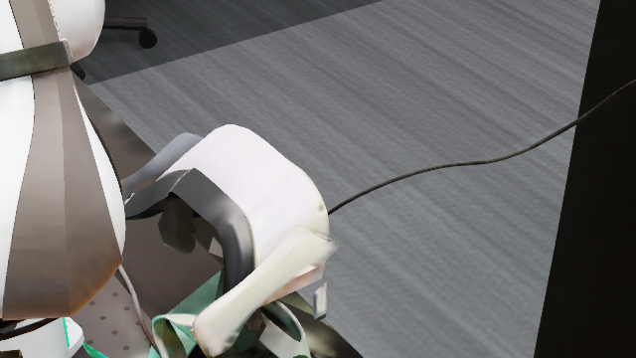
farther from viewpoint pixel x=397, y=317 vs pixel x=199, y=323 - Pixel x=397, y=317.
closer: pixel x=286, y=261 or pixel x=139, y=186 - Pixel x=286, y=261.
farther from lens, pixel x=149, y=255 or pixel x=101, y=355 - Pixel x=149, y=255.
measured depth of the curved shell at x=255, y=233 - 91 centimeters.
pixel x=81, y=89 depth estimate - 149 centimeters.
distance between the curved shell at x=255, y=233 and pixel x=101, y=355 - 21 centimeters.
range pixel x=139, y=186 to pixel x=149, y=255 - 13 centimeters.
pixel x=397, y=317 / pixel x=286, y=261 distance - 156 centimeters.
